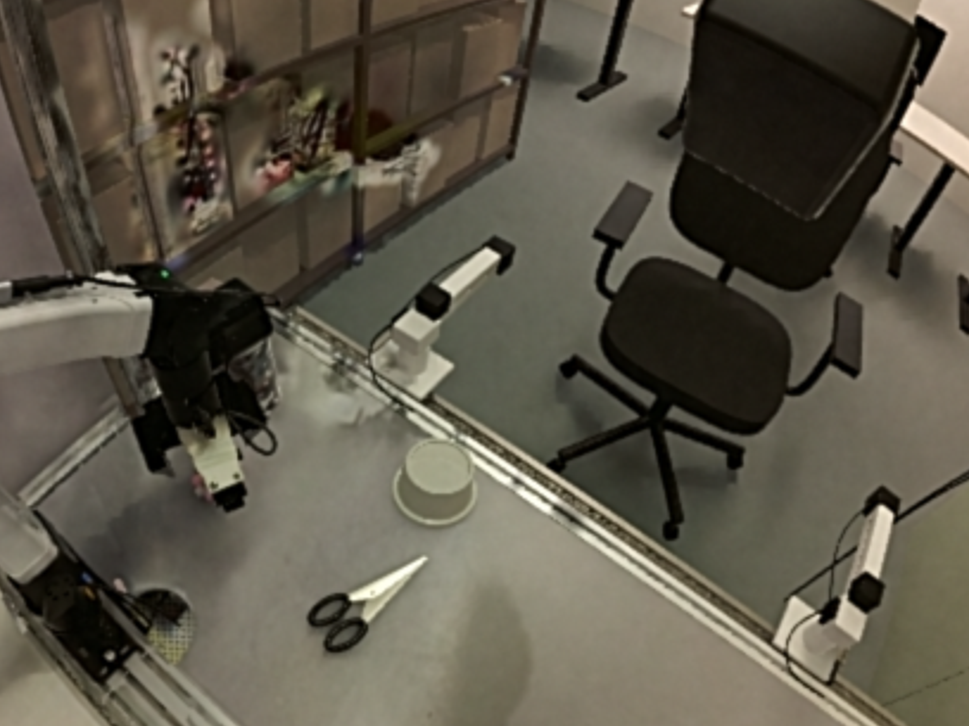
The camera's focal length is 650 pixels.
- object width the upturned tub near x=428, y=501: 0.10 metres
- the scissors near x=374, y=603 camera depth: 0.72 metres
